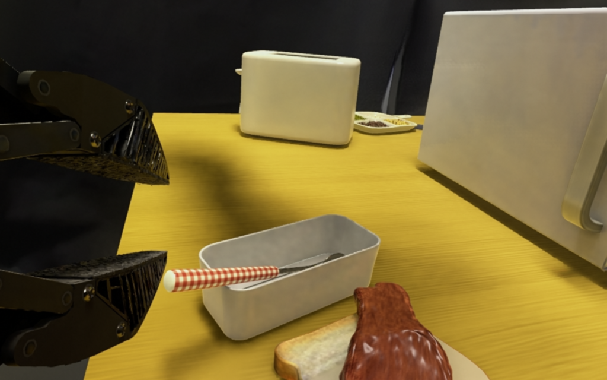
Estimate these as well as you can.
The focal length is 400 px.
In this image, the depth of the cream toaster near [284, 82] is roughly 75.6 cm.
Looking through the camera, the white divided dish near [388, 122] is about 97.6 cm away.
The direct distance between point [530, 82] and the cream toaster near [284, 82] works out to 42.7 cm.
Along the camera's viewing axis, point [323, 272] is 31.1 cm out.
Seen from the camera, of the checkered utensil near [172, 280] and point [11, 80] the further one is the checkered utensil near [172, 280].
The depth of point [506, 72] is 49.3 cm.
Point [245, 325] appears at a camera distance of 28.5 cm.
